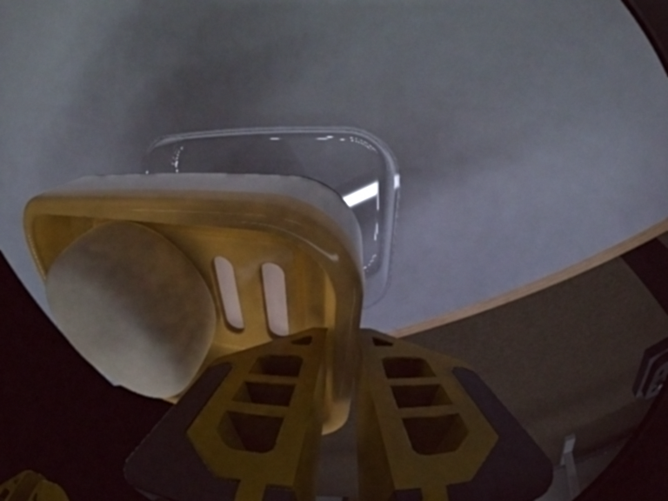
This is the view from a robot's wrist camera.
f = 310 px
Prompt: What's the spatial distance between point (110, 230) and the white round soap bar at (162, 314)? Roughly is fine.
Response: roughly 0.03 m

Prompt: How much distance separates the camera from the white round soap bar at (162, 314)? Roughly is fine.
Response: roughly 0.08 m

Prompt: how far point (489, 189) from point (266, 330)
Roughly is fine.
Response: roughly 0.12 m

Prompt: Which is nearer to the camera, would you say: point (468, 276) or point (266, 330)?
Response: point (266, 330)

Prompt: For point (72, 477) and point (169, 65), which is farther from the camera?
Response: point (72, 477)

